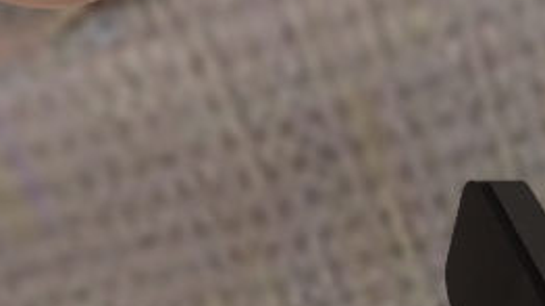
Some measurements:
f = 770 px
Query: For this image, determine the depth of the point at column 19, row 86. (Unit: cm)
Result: About 19.5 cm
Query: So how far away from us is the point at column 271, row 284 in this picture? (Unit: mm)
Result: About 226 mm
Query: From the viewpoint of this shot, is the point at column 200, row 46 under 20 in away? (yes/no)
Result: Yes
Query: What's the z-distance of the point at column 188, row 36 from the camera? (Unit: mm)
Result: About 195 mm
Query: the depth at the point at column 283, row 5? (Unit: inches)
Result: About 7.6 in
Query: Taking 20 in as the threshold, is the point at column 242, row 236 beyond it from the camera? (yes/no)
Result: No
